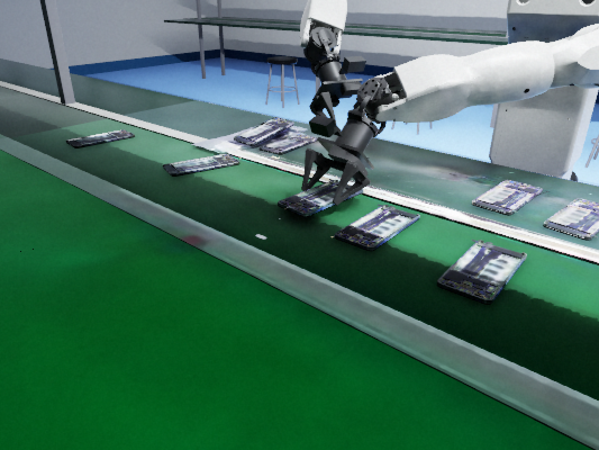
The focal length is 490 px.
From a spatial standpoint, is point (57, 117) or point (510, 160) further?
point (57, 117)

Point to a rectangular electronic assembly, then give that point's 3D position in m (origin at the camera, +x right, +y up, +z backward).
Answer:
(252, 140), at (-0.123, 0.221, -1.267)

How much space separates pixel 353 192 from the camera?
0.89m

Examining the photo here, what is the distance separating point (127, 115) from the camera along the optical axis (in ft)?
5.12

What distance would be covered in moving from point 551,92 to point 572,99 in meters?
0.05

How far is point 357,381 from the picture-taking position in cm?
50.9

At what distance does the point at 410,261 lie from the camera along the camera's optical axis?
73.7 cm

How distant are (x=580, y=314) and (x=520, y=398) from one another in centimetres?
19.9

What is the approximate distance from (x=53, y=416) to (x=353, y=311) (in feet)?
1.14

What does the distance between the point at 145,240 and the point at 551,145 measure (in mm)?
937

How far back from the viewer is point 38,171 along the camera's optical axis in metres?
1.08

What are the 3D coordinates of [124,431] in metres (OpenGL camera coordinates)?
(-0.162, -0.191, -0.449)

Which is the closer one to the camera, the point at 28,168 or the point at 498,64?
the point at 498,64

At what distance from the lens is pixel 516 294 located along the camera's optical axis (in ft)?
2.17

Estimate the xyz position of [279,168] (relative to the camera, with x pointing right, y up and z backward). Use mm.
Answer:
(-46, 128, -1101)

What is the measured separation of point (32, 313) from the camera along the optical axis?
61.0cm

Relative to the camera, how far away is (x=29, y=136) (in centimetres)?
134.1

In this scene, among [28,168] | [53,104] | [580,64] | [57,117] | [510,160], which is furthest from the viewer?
[53,104]
